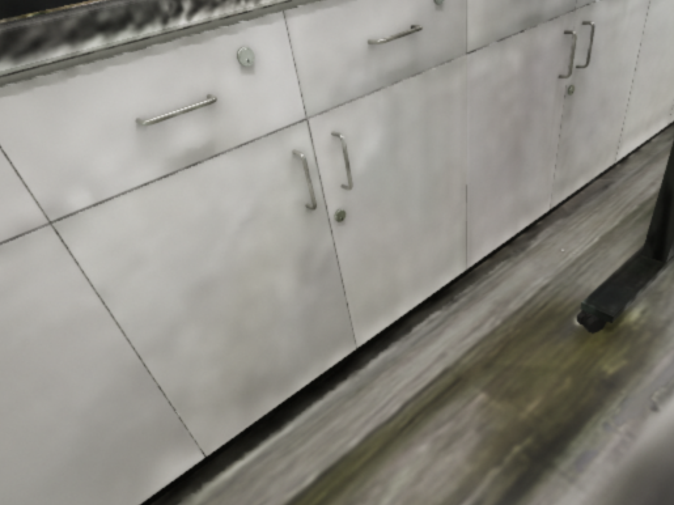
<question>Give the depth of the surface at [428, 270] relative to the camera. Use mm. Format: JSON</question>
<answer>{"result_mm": 1076}</answer>
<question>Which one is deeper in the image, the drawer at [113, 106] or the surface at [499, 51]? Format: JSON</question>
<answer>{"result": "surface at [499, 51]"}</answer>
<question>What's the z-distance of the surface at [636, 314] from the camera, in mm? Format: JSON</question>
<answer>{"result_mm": 1092}</answer>
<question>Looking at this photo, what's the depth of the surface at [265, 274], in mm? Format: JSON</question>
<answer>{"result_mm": 770}</answer>
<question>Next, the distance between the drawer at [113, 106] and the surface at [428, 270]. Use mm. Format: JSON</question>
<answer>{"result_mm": 776}</answer>
